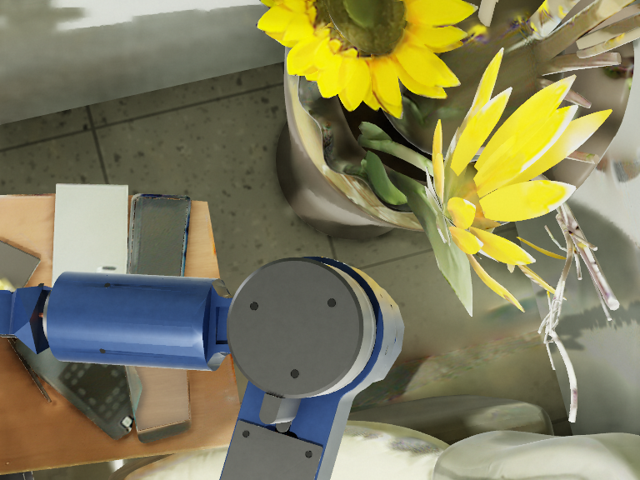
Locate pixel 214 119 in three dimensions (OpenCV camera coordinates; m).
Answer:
(-0.174, -0.199, 2.054)

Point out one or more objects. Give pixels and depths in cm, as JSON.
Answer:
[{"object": "dark grey rectangular slab", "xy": [165, 246], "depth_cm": 126.4}, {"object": "brown vase", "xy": [469, 147], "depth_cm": 107.0}, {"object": "pinkish-grey screen panel", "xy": [148, 402], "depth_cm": 124.7}]

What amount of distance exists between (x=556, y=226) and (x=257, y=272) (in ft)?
4.283

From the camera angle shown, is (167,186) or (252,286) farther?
(167,186)

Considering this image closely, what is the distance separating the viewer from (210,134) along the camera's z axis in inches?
80.73

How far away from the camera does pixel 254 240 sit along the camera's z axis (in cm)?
204.3

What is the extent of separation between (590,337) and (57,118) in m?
0.914

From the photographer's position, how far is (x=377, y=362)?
2.264 feet

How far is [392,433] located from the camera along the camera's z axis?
1.476 meters

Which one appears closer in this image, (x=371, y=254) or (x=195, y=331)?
(x=195, y=331)

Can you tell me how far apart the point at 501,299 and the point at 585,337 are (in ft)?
0.721

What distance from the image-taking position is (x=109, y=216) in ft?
4.134

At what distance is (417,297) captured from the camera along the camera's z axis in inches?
81.46

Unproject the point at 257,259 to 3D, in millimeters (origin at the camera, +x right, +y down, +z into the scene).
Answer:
(-103, 32, 2041)

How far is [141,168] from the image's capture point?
6.662 feet

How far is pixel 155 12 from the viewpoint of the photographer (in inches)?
63.48

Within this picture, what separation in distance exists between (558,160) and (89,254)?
1.582ft

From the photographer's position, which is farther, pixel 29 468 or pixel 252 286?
pixel 29 468
